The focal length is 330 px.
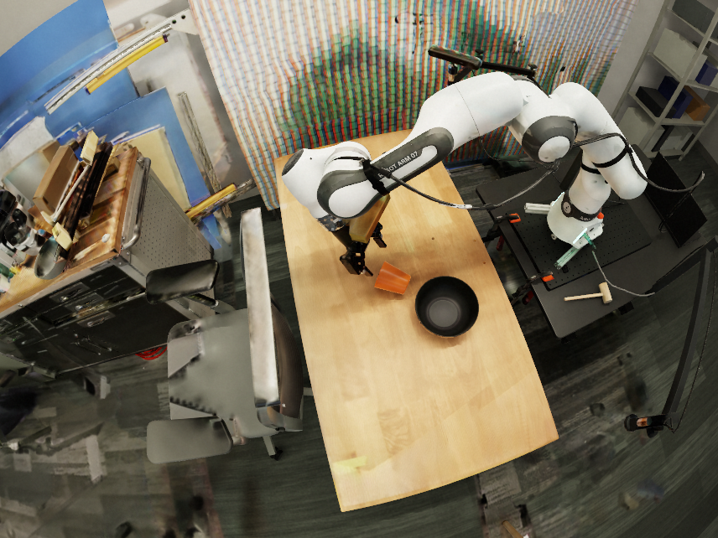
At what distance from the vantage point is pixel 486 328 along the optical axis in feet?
2.853

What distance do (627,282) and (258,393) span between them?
118.4 centimetres

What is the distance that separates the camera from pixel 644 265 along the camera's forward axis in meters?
0.928

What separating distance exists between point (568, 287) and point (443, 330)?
453mm

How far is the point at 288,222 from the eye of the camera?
1080 millimetres

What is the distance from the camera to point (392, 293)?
0.939 meters

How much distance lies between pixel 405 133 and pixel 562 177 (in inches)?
25.88

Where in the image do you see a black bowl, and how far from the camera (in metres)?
[449,296], 0.912 metres

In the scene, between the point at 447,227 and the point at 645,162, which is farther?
the point at 645,162

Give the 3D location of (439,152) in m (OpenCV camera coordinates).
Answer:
(0.134, -0.196, 0.524)

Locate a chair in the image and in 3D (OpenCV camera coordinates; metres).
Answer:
[213,390], at (-0.531, 0.436, 1.082)

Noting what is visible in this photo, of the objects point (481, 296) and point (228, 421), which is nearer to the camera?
point (481, 296)

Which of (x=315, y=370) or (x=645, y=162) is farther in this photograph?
(x=645, y=162)

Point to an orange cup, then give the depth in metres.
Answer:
(392, 282), 0.889 metres

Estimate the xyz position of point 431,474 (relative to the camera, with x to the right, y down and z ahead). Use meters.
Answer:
(0.177, 0.508, 0.704)

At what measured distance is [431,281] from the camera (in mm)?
883

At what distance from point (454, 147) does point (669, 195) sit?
1.150 metres

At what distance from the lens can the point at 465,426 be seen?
0.753m

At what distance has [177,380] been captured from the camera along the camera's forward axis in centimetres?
110.3

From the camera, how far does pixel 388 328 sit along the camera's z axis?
892 millimetres
